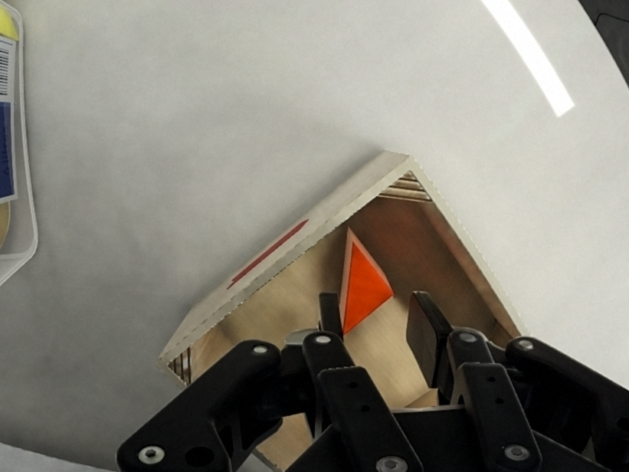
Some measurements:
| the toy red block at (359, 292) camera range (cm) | 19 |
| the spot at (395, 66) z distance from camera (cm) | 20 |
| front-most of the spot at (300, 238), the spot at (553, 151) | spot at (300, 238) |
